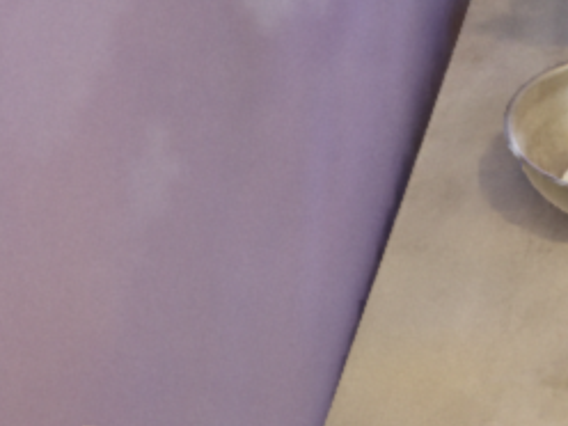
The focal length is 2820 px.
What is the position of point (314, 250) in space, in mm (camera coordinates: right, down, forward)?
(24, 29, 2163)

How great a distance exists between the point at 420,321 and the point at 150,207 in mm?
668

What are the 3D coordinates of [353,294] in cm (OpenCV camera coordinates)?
(5.8, 6.7, 232.9)

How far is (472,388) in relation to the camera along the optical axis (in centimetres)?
225.0

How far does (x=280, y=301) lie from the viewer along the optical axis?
205.6 cm

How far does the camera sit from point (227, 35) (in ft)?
6.047

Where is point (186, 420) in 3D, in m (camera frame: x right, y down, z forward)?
(-0.062, 0.132, 1.809)

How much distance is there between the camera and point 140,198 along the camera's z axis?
5.457 ft

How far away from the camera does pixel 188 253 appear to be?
1784 mm

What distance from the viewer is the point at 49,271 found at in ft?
4.909

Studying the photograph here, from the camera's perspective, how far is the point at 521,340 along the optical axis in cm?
229.0

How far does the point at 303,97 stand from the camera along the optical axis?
6.836ft

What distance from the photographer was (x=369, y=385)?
89.08 inches

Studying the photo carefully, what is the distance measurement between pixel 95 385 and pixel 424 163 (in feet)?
3.035

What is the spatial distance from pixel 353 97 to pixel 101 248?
2.319 ft
